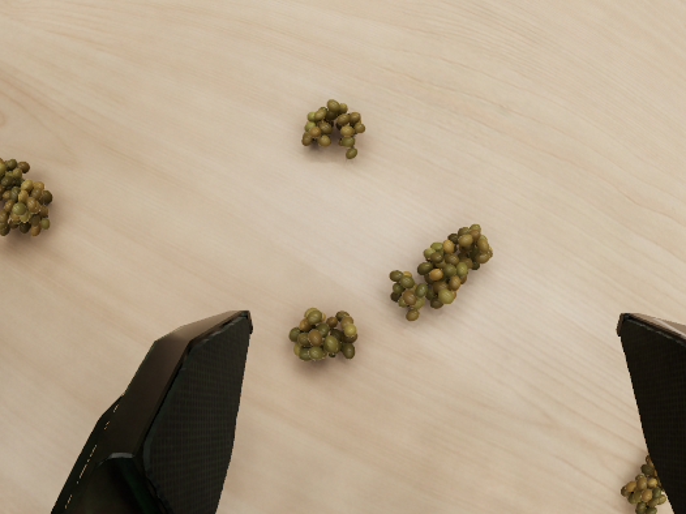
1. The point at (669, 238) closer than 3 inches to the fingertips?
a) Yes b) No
b
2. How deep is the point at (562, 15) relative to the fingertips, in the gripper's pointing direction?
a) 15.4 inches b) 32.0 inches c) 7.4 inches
c
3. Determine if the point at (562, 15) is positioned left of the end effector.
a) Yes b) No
b
